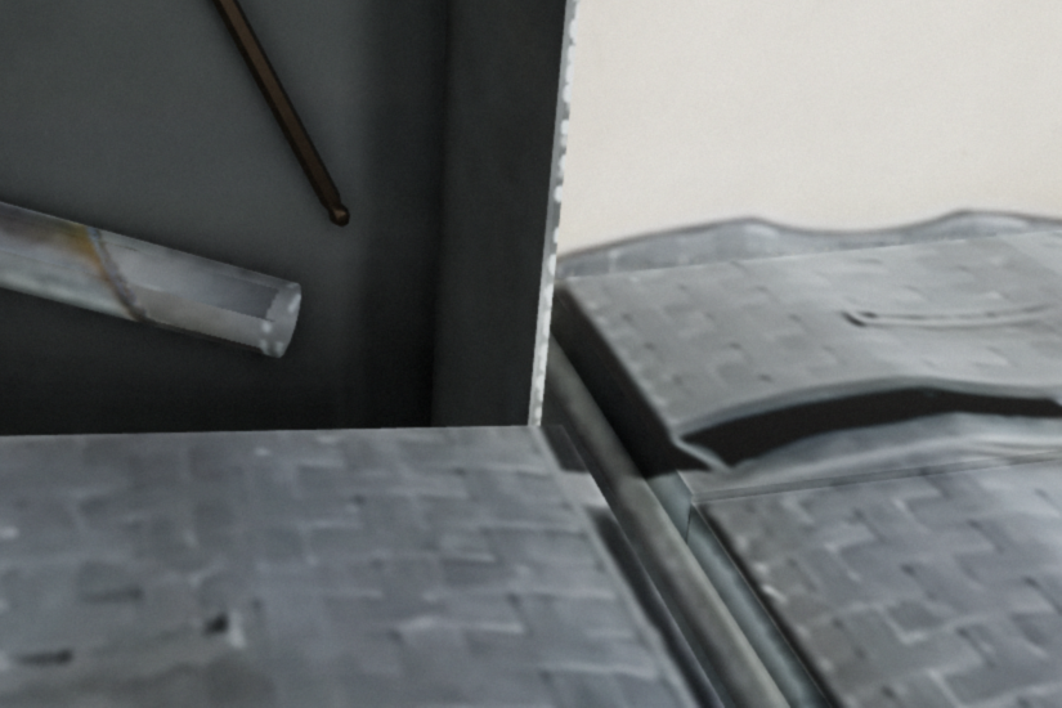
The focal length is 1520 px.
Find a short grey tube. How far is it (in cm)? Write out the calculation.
Position in the image: (129, 282)
Opposite edges: (26, 293), (46, 215)
Size in the image = √((46 - 26)² + (293 - 215)²) = 81 px
Physical size ≈ 3.0 cm
Distance from the camera = focal length × physical size / size in the image = 1520 × 3.0 / 81 = 56.3 cm
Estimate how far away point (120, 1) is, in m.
0.557
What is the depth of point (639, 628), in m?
0.352
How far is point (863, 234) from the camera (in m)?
0.671
